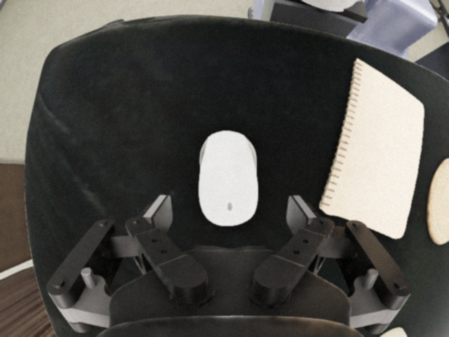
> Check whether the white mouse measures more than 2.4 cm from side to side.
Yes.
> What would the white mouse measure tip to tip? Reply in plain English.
I make the white mouse about 10.0 cm.
